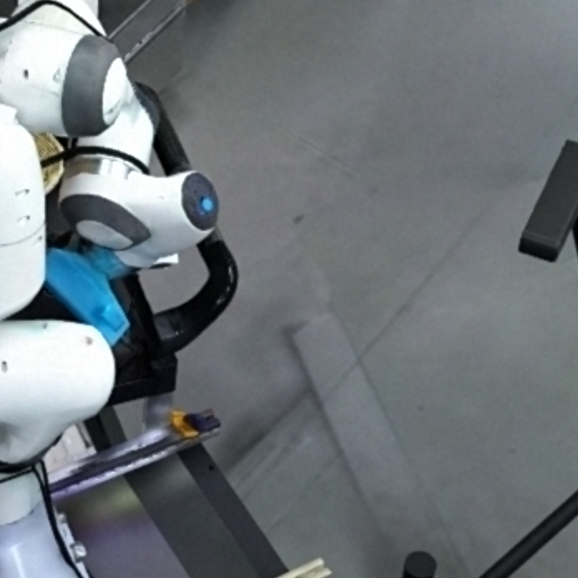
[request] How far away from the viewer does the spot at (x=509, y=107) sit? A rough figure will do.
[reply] 16 ft
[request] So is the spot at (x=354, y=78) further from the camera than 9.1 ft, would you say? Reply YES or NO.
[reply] YES
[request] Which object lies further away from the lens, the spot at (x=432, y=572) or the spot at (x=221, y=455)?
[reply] The spot at (x=221, y=455)
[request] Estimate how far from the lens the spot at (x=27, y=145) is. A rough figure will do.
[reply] 9 ft
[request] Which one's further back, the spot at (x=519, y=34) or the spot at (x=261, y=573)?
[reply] The spot at (x=519, y=34)
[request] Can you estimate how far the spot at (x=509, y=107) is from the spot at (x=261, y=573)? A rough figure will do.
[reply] 6 ft
